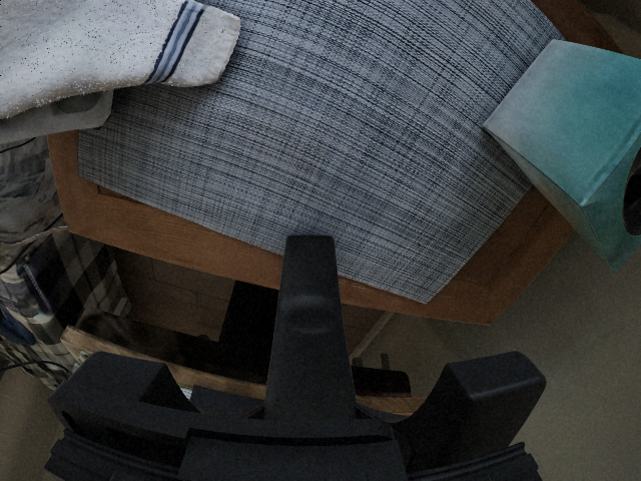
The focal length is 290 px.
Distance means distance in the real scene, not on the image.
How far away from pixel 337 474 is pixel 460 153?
0.252 metres

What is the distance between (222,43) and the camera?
16.4cm

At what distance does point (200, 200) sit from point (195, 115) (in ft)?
0.272

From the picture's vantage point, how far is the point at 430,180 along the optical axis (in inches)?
9.53

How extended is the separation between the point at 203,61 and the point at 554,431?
2.657 ft

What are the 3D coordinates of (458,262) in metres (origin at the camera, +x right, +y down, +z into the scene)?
(0.157, 0.025, 0.303)

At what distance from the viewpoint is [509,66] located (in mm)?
169

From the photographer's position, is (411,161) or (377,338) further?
(377,338)

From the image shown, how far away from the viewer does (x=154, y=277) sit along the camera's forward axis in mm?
1242

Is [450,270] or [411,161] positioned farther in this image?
[450,270]

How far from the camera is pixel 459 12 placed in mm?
148

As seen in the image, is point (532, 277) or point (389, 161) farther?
point (532, 277)

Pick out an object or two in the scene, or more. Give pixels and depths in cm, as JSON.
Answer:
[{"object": "dark grey bar", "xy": [322, 354], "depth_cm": 15.5}, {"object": "power cord", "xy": [20, 244], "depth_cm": 19.1}]

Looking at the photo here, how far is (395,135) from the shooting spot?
0.714 ft

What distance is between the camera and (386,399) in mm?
396

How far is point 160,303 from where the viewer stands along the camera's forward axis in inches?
54.08

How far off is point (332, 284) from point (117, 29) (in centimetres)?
23.6

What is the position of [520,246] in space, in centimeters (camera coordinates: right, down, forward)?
(23.9, 0.7, 28.7)
